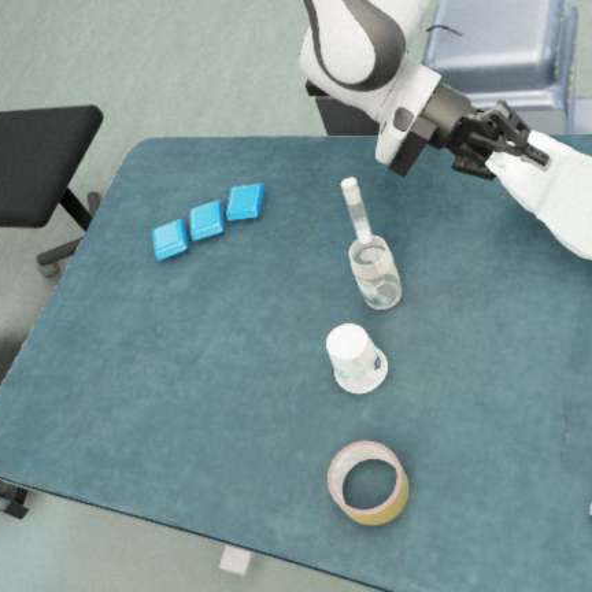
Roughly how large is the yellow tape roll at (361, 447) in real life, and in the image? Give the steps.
True size ~ 10.0 cm
Opposite edges: (344, 448), (392, 519)
Apparent size = sqrt((392 - 344)**2 + (519 - 448)**2) = 86 px
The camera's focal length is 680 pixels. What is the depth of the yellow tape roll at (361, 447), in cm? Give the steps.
Distance from the camera = focal length * true size / apparent size = 680 * 10.0 / 86 = 79.1 cm
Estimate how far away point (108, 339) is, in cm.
113.4
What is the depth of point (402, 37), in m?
0.741
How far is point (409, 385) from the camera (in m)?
0.911
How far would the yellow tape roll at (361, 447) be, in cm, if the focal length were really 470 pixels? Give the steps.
Distance from the camera = focal length * true size / apparent size = 470 * 10.0 / 86 = 54.7 cm
